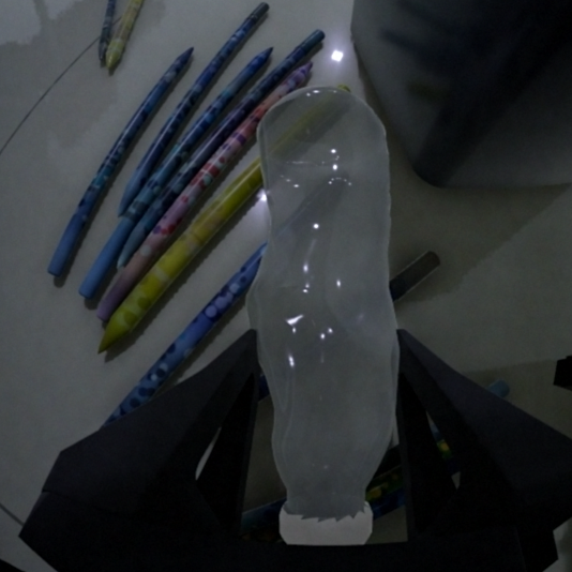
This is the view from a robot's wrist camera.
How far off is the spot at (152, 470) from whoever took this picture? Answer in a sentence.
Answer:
In camera coordinates, the spot at (152, 470) has a depth of 4.5 cm.
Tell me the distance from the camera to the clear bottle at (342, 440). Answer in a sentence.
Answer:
In this image, the depth of the clear bottle at (342, 440) is roughly 9.1 cm.
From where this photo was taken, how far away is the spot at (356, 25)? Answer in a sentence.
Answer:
The camera is separated from the spot at (356, 25) by 17.4 cm.
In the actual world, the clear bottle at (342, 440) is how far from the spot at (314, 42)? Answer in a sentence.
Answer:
The actual distance between the clear bottle at (342, 440) and the spot at (314, 42) is close to 21.1 cm.
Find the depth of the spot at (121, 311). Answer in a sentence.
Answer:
The distance between the lens and the spot at (121, 311) is 12.9 cm.
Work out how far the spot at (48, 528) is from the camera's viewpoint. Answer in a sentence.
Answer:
The z-distance from the camera to the spot at (48, 528) is 3.4 cm.
